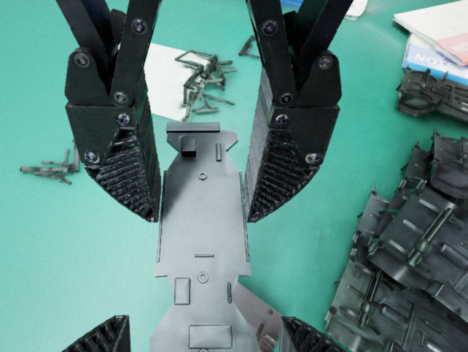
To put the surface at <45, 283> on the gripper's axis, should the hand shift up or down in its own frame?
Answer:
down
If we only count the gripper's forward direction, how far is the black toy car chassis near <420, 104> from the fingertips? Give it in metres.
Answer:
0.282 metres
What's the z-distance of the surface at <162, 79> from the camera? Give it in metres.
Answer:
0.429 metres
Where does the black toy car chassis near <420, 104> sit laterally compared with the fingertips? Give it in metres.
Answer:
right by 0.291 metres
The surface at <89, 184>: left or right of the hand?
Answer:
left
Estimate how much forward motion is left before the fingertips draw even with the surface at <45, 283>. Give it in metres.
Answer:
0.138 metres
